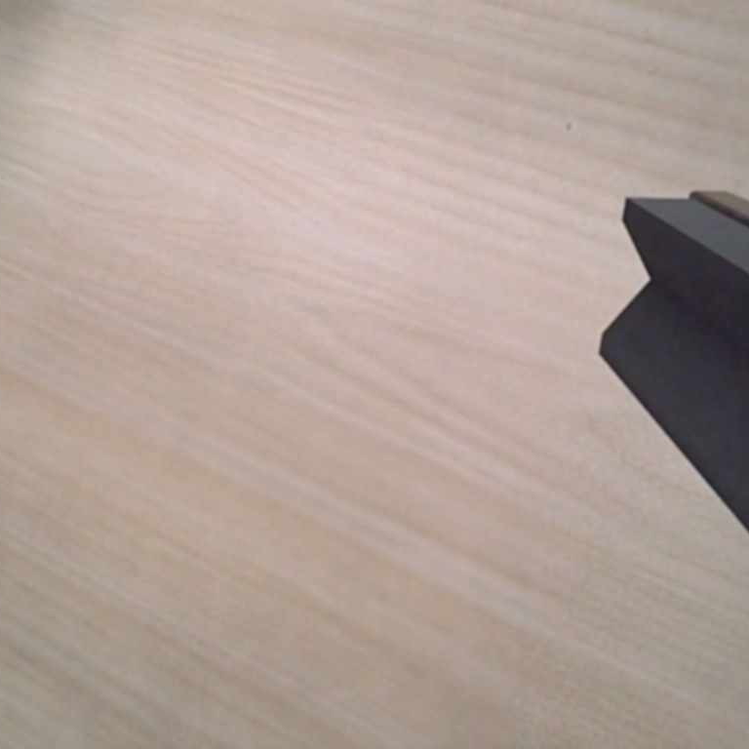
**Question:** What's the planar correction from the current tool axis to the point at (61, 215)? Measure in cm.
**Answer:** Left by 8.4 cm / down by 4.5 cm.

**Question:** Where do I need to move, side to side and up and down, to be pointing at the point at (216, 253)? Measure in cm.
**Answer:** Left by 2.5 cm / down by 5.2 cm.

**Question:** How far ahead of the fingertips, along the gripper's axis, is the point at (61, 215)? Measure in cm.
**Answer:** Around 20.9 cm.

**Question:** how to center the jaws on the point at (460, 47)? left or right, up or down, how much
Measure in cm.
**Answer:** Right by 5.5 cm / up by 1.4 cm.

